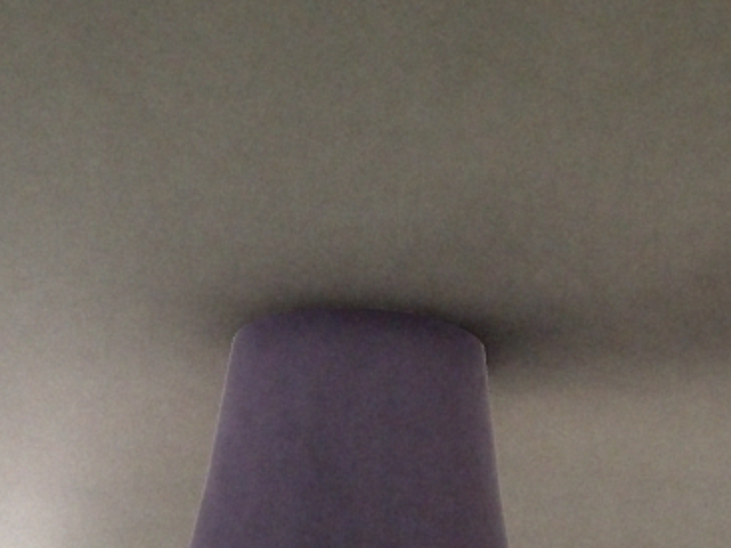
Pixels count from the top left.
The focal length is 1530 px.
- What distance separates pixel [70, 331] from the camera, in centimeters?
- 10.4 cm.
- depth from camera for pixel [471, 393]
Report lengths in centimeters.
- 9.9 cm.
- Tell me how far it is between pixel [516, 242] and pixel [377, 303]. Report lengths in centimeters.
- 1.4 cm.
- Which of pixel [279, 331] or pixel [273, 118] is the shorter distance from the camera?
- Pixel [273, 118].
- What's the z-distance of pixel [516, 242] from the camera, in centimeters?
- 8.6 cm.
- Give the 3D distance separating pixel [70, 331] and pixel [471, 393]. Report lengths in centimeters.
- 2.8 cm.
